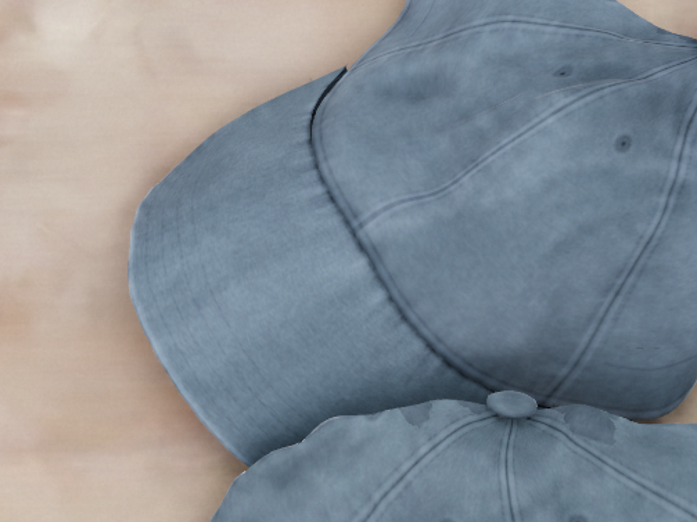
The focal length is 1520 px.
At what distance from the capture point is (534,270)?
504 millimetres

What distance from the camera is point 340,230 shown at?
20.32 inches

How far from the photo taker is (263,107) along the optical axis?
0.57 meters

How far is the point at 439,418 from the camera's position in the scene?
49.0 centimetres

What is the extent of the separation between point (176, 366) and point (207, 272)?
0.03m

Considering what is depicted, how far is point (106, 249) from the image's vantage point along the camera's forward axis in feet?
1.85

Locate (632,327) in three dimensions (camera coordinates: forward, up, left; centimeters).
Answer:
(52.4, -2.3, -9.8)

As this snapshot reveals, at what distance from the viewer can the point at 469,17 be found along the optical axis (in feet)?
1.82

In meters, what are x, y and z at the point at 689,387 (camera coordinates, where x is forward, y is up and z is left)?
(0.538, -0.045, -0.120)

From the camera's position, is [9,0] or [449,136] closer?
[449,136]

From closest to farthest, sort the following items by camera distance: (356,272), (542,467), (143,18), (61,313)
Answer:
(542,467)
(356,272)
(61,313)
(143,18)

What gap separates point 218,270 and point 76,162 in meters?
0.10

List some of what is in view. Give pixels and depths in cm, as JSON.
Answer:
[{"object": "blue grey hat", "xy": [477, 202], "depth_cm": 49.9}]

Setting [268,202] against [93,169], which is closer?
[268,202]

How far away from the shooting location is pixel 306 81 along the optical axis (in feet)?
1.93

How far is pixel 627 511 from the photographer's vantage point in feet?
1.53

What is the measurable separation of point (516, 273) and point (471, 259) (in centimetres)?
1.5

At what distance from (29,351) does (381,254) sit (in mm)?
137
